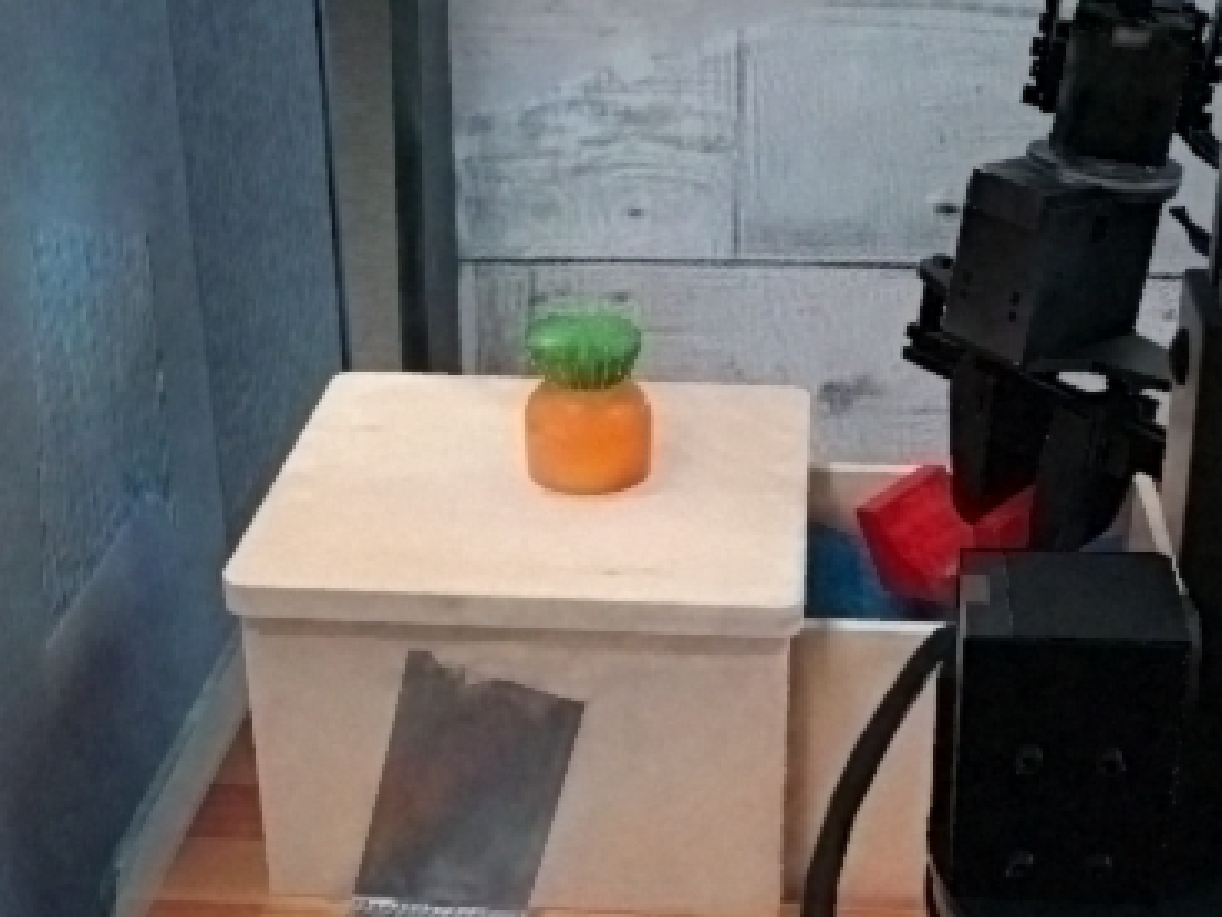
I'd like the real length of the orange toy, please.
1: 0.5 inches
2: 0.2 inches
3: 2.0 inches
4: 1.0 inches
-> 3
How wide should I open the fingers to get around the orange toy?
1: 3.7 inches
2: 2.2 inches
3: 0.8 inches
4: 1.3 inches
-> 4
